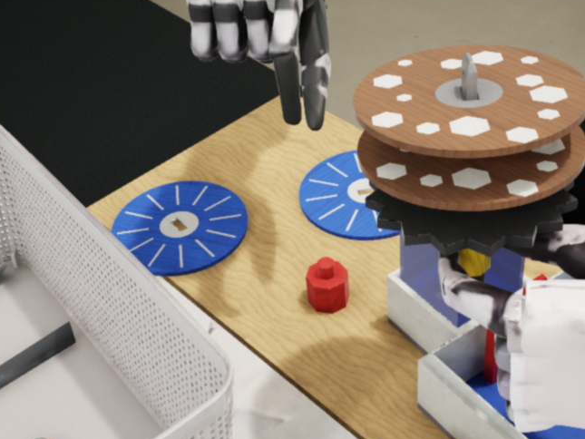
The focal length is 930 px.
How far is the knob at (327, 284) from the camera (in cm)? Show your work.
True span ≈ 4.3 cm
Edge pixels: (325, 256), (329, 313)
Span in pixels = √((329 − 325)² + (313 − 256)²) = 57 px
Distance = focal length × true span ÷ span in pixels = 930 × 4.3 ÷ 57 = 70.2 cm
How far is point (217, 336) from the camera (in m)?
0.664
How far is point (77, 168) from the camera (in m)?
2.108
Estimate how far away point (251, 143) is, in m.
0.833
